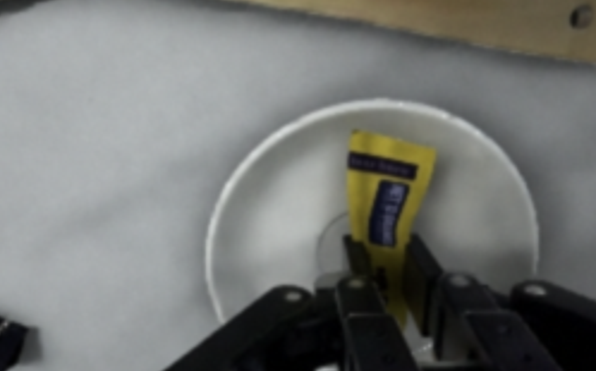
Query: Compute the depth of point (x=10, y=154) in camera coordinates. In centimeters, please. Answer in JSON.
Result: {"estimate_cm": 16.8}
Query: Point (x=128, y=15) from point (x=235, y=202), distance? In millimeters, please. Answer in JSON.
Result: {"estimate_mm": 75}
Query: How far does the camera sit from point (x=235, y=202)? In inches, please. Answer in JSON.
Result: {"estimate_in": 6.1}
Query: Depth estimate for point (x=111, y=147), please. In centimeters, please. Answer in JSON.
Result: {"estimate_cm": 16.8}
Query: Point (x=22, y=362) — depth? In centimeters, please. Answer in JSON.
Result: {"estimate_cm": 19.4}
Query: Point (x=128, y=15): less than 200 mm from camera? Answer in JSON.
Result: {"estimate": true}
